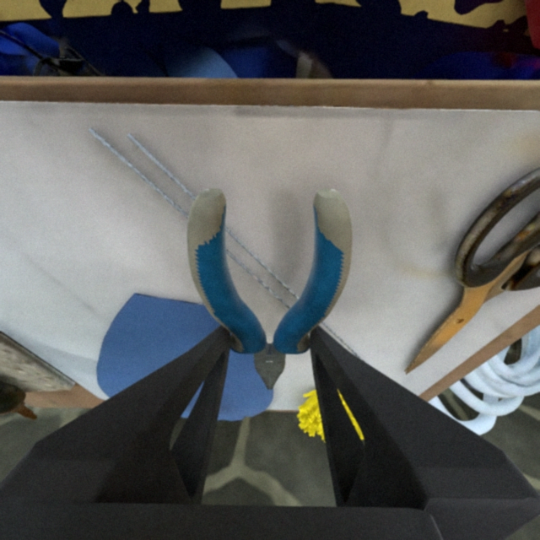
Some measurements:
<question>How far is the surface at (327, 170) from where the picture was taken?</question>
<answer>8.8 centimeters</answer>
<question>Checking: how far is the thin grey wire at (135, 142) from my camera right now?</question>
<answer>8.0 centimeters</answer>
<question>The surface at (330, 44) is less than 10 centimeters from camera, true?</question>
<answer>Nope</answer>
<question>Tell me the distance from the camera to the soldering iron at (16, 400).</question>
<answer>21.6 centimeters</answer>
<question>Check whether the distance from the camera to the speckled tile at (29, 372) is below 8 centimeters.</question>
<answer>Nope</answer>
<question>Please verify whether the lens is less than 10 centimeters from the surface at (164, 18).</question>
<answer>Nope</answer>
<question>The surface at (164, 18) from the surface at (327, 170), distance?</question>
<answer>36.2 centimeters</answer>
